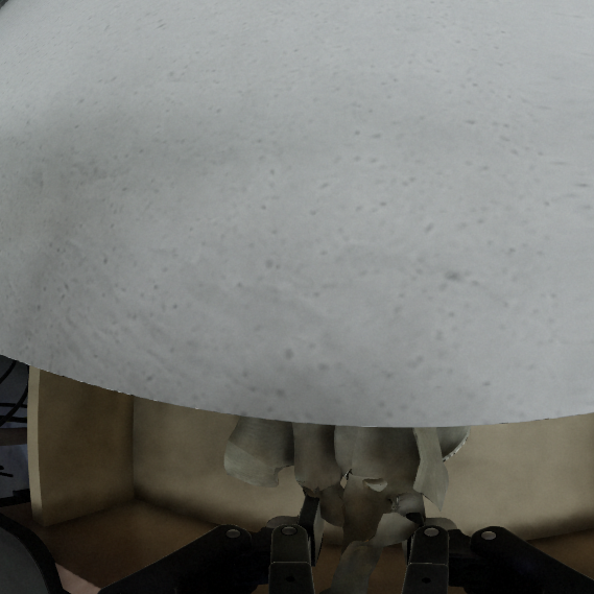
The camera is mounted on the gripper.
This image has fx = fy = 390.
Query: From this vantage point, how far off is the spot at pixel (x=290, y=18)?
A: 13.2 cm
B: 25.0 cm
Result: A
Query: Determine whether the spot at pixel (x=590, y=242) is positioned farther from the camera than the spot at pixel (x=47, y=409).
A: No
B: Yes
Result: A
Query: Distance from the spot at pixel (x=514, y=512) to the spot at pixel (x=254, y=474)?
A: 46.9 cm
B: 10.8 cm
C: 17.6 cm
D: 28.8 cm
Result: C
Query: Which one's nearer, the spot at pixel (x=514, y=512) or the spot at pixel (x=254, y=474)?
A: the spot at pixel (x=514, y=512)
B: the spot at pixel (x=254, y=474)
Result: B
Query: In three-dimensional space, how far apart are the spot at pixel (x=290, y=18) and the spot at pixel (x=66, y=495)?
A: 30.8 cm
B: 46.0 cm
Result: A
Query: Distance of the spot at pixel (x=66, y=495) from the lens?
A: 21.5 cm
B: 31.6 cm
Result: A
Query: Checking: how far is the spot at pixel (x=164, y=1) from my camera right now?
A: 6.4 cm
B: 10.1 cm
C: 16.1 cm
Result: C
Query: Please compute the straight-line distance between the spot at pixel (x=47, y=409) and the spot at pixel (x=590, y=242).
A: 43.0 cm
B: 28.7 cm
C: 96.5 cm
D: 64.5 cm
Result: B
